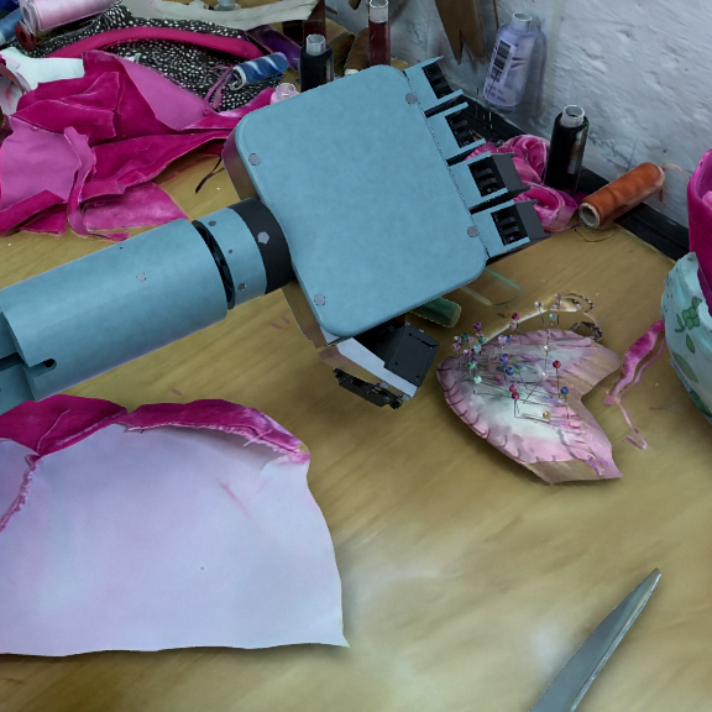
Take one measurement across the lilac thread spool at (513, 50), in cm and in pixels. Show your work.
Physical size ≈ 6.4 cm
Edges: (498, 113), (523, 13)
Size in pixels = √((523 - 498)² + (113 - 13)²) = 103 px
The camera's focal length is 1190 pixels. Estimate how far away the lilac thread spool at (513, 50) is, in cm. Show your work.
Depth = focal length × physical size / size in pixels = 1190 × 6.4 / 103 = 73.9 cm
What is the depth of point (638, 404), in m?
0.614
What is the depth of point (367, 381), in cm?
52.7
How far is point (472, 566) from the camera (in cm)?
55.3
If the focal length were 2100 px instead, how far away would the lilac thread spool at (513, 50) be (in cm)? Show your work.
Depth = focal length × physical size / size in pixels = 2100 × 6.4 / 103 = 130.5 cm
